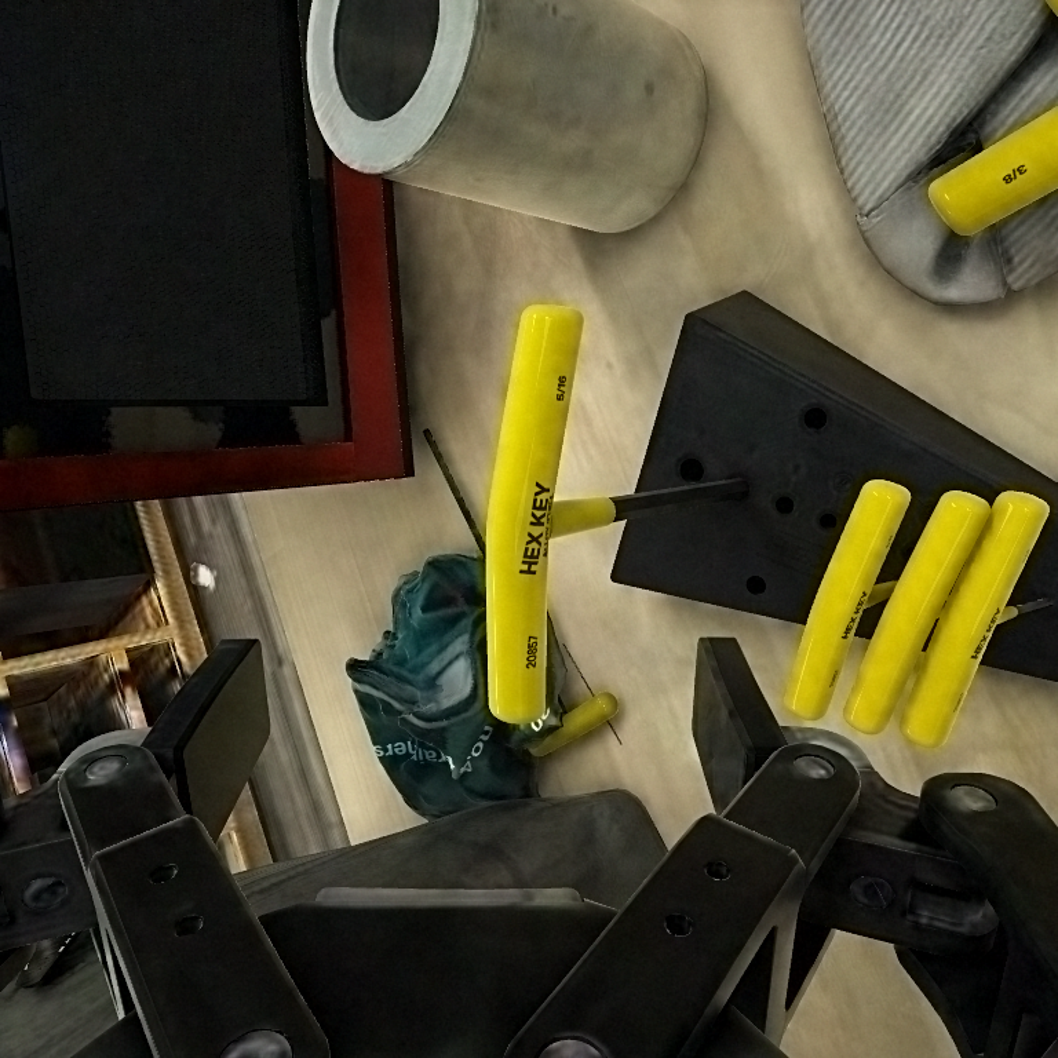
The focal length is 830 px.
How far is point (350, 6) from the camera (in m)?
0.326
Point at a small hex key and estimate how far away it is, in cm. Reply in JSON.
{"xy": [901, 652], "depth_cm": 23.9}
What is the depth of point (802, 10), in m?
0.339
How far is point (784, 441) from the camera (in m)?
0.342
